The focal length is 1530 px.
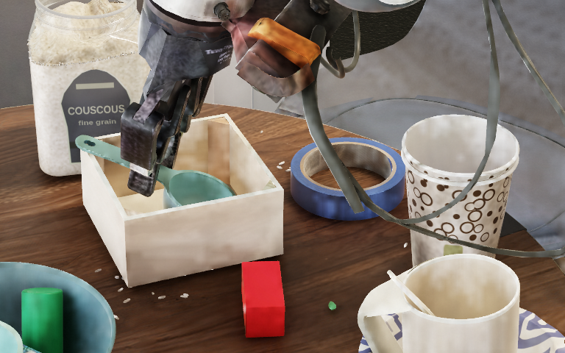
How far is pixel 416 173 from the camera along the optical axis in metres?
1.129

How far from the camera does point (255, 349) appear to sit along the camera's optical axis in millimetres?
1134

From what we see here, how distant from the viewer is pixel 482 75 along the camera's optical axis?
9.355ft

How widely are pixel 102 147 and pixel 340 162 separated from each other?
0.257 m

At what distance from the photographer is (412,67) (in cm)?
289.0

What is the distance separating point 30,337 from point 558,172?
5.429ft

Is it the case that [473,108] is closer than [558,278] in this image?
No

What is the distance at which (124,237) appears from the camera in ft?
3.849

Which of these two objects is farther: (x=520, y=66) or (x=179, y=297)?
(x=520, y=66)

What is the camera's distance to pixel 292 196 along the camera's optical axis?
4.304 ft

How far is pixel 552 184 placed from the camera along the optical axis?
2.562 m

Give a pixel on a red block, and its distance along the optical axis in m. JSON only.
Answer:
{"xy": [259, 304], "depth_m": 1.133}

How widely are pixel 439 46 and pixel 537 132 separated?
27.9cm

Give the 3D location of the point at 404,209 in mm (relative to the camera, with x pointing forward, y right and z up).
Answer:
(1297, 103, -28)

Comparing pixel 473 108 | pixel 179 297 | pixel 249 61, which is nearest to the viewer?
pixel 249 61

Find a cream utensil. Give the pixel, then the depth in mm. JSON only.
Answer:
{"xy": [417, 300], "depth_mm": 1004}

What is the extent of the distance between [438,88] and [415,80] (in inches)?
1.87

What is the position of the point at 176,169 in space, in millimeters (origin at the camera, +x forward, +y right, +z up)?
(1313, -90, 6)

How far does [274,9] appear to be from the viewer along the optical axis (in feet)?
3.754
